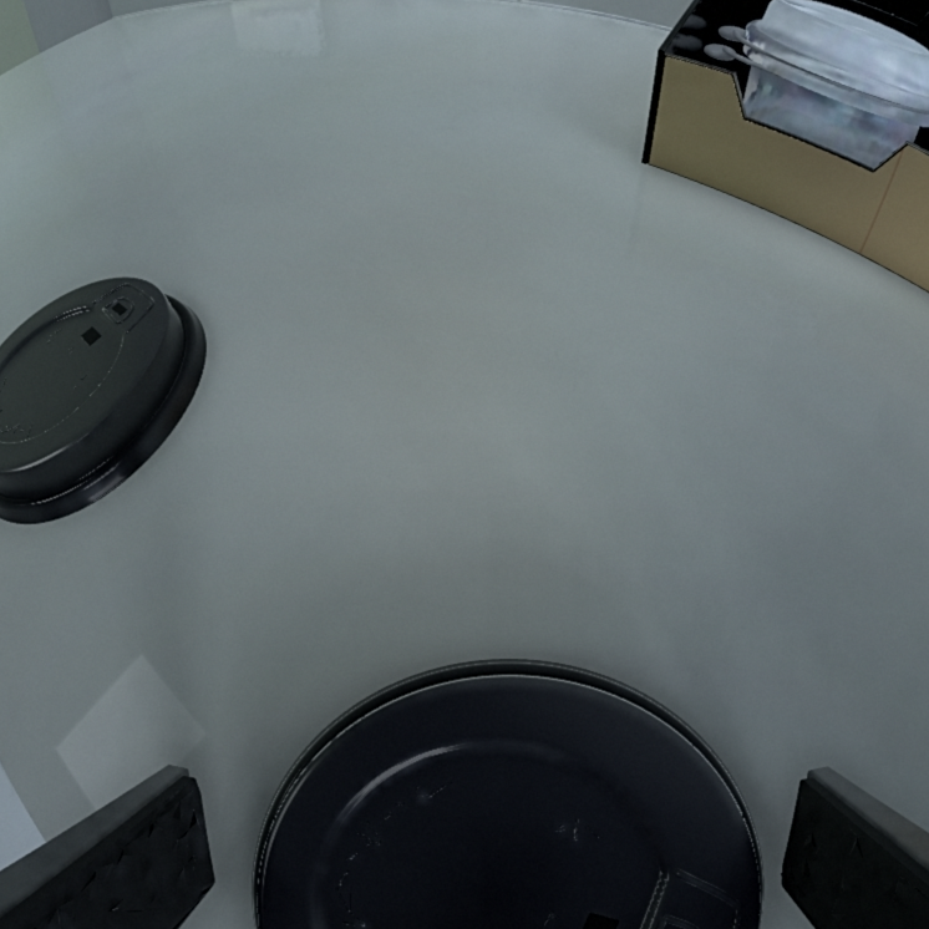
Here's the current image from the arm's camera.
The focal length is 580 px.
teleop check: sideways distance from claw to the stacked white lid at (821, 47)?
11.8 cm right, more or less.
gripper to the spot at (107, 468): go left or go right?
Left, no doubt.
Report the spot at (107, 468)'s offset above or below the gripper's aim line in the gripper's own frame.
The gripper's vertical error to the spot at (107, 468), expressed in its own frame, is 6.4 cm up.
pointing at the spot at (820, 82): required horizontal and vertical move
11.7 cm right and 20.7 cm up should do it.
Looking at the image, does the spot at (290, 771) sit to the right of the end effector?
no
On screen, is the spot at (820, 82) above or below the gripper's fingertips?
In the frame, the spot at (820, 82) is above the gripper's fingertips.
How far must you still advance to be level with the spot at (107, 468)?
Approx. 4.4 cm.
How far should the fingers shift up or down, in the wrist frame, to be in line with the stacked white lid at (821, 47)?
Just 22.0 cm up.
